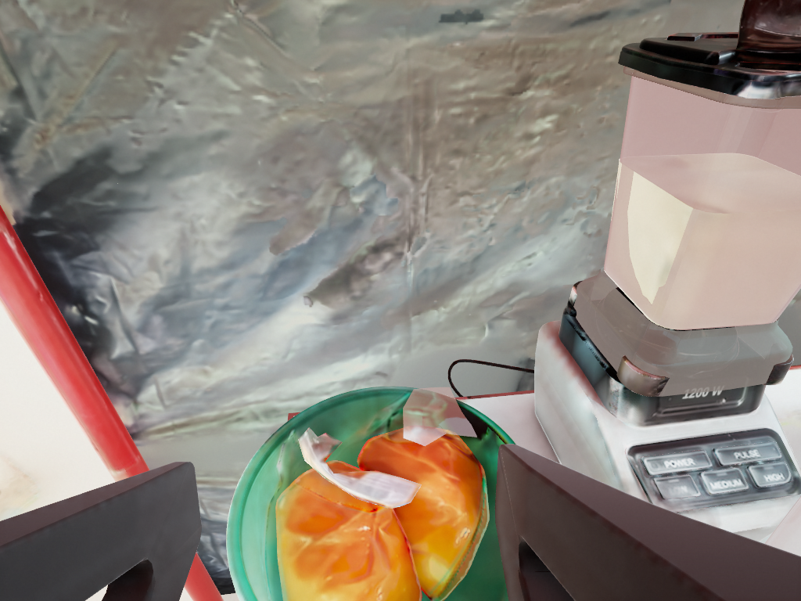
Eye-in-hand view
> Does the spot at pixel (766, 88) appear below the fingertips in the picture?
No
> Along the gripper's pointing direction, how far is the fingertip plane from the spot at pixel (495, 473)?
34.1 cm
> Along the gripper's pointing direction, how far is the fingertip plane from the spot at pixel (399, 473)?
33.3 cm
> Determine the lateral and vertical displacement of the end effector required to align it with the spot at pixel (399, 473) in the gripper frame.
Right by 0.8 cm, down by 22.5 cm
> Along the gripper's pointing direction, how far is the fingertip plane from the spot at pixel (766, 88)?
21.1 cm
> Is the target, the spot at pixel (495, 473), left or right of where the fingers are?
Right
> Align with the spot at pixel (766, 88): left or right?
Right
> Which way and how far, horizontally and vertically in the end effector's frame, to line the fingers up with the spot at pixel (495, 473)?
Right by 10.2 cm, down by 23.1 cm
